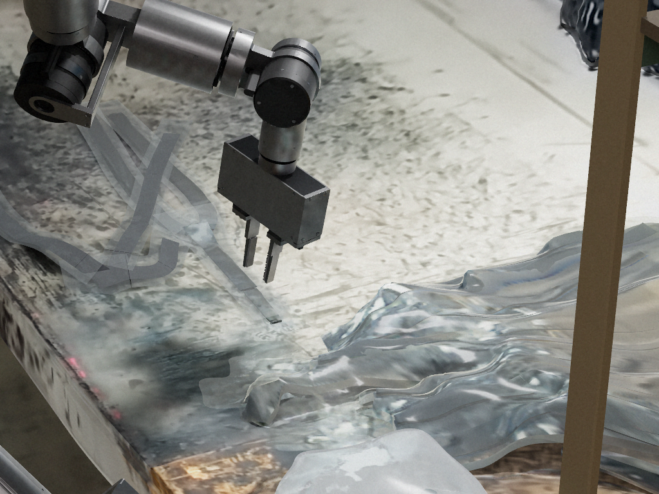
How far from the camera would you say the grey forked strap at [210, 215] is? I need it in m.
2.73 m
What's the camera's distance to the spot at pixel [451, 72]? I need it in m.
3.18 m
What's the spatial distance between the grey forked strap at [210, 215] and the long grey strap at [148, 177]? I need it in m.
0.15 m
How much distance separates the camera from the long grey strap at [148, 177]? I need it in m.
2.82 m
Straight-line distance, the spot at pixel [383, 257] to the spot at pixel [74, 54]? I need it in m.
0.67 m
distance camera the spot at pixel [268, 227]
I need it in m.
2.33 m
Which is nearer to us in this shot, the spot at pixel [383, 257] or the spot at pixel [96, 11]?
the spot at pixel [96, 11]
